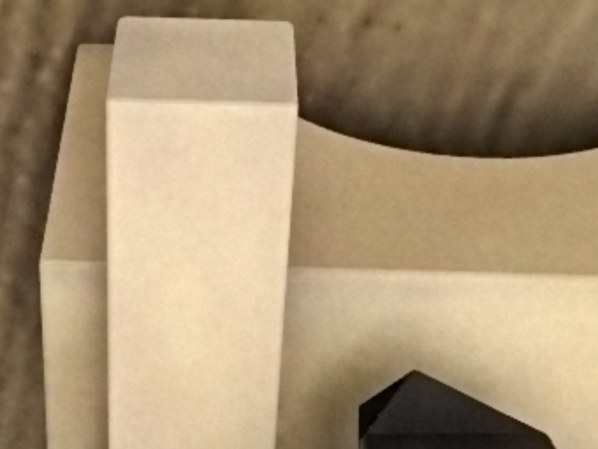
Point (259,395) lies at roughly 94 millimetres from the camera.
The distance between the lens and point (577,386) is 107 millimetres.
Of the two, point (398,122) and point (90,242), the farther is point (398,122).
The estimated depth of point (546,191) from the camera is 110 millimetres.
Seen from the camera, point (454,103) lies at a depth of 129 millimetres.
Point (577,386) and point (259,395) are 25 millimetres apart.
